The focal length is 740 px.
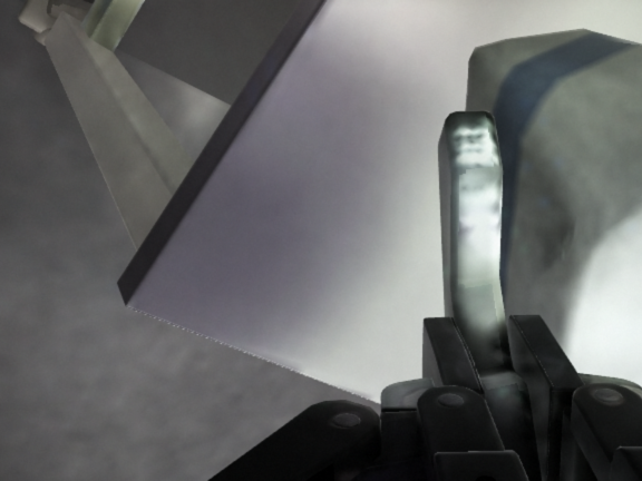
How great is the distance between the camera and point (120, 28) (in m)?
0.835

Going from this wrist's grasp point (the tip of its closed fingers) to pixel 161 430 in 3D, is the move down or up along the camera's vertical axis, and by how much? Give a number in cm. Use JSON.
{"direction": "down", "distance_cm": 32.4}

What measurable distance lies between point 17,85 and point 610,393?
3.359 ft

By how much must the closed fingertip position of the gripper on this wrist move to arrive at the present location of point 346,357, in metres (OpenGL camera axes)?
(-0.021, -0.045, -0.286)

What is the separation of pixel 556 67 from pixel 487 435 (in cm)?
14.0

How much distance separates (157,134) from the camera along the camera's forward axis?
57.2 centimetres

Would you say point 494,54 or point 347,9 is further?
point 347,9

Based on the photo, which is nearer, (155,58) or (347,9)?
(347,9)

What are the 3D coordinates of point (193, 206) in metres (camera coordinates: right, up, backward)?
(-0.063, 0.017, -0.369)

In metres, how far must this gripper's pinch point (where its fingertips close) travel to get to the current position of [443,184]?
0.041

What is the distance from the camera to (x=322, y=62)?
36.3cm

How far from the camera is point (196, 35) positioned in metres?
1.075

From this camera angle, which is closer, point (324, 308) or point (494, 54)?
point (494, 54)

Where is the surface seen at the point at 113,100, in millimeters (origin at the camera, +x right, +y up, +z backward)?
(-170, 115, -608)

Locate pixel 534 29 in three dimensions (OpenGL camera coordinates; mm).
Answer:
(117, 116, -405)

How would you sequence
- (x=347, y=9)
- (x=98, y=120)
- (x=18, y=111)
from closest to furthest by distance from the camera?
(x=347, y=9)
(x=98, y=120)
(x=18, y=111)

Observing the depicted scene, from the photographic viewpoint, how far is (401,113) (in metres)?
0.394

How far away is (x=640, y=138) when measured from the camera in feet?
0.624

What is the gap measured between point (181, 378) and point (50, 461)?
26.5 cm

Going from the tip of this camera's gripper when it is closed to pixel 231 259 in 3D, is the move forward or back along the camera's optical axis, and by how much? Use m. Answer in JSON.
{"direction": "forward", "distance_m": 0.221}

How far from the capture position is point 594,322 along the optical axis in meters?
0.200

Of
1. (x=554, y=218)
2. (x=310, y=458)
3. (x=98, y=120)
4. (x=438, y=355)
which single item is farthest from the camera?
(x=98, y=120)

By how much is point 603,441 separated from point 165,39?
3.396 ft

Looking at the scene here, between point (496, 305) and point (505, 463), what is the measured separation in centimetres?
7.0

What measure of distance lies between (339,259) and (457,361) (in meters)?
0.277

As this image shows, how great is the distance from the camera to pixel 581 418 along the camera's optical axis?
0.120m

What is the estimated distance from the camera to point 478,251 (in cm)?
16.5
